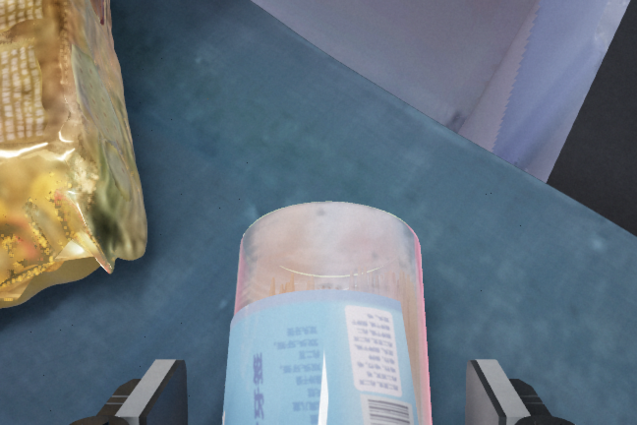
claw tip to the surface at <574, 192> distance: 26.4 centimeters
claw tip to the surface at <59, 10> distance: 13.9 centimeters
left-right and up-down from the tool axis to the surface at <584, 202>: right by 13.8 centimeters, up by 1.8 centimeters
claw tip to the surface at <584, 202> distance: 26.6 centimeters
